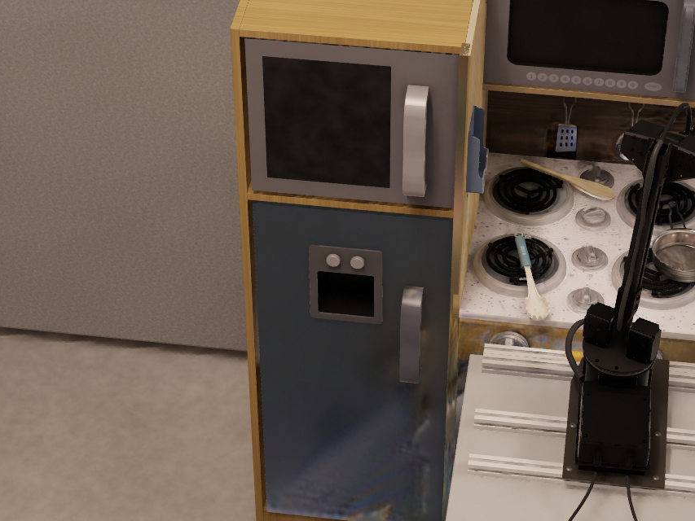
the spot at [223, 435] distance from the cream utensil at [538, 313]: 2.8 feet
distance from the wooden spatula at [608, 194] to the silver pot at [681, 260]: 0.7 feet
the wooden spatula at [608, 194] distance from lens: 10.0 feet
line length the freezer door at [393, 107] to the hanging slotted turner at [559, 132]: 1.6 feet
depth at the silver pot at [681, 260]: 9.5 feet
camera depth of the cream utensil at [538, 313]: 9.3 feet
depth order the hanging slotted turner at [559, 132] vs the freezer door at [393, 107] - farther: The hanging slotted turner
